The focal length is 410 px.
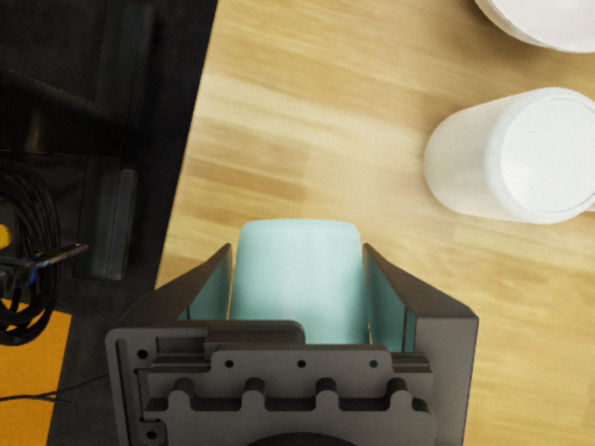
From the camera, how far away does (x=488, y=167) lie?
20.4 cm

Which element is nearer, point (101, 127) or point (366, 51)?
point (366, 51)

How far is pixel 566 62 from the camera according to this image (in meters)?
0.285

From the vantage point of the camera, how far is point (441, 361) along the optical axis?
0.435 ft

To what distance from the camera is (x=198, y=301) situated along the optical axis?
146 mm

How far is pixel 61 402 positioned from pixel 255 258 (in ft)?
3.532

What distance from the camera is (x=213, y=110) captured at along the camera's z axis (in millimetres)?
262

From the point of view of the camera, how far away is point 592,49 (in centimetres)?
23.5

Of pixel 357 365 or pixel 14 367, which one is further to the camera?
pixel 14 367

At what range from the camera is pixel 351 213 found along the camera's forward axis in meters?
0.281

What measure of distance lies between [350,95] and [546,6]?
0.472ft

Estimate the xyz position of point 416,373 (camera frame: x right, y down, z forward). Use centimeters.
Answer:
(3.3, 4.2, 11.3)

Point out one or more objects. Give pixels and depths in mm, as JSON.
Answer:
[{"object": "white mug", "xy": [485, 150], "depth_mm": 205}]

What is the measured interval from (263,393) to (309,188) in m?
0.181

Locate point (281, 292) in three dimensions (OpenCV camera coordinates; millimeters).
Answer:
(-6, 28, 162)

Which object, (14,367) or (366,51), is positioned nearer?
(366,51)

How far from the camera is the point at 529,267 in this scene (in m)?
0.303

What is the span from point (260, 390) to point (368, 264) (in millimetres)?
93
